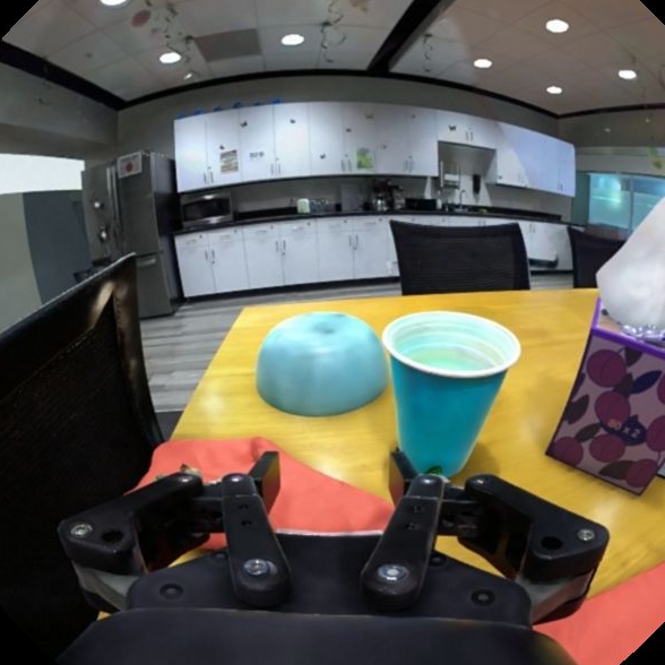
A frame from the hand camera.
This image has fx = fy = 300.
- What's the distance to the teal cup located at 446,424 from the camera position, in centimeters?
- Close to 18cm.
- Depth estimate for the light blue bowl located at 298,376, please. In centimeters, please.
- Estimated at 30cm.
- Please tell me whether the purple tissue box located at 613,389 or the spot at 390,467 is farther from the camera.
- That would be the purple tissue box located at 613,389.
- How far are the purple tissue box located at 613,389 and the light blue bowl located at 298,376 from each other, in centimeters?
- About 29cm, straight-line.
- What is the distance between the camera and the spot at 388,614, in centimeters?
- Approximately 4cm.
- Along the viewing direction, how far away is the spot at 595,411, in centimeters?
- That's 17cm.
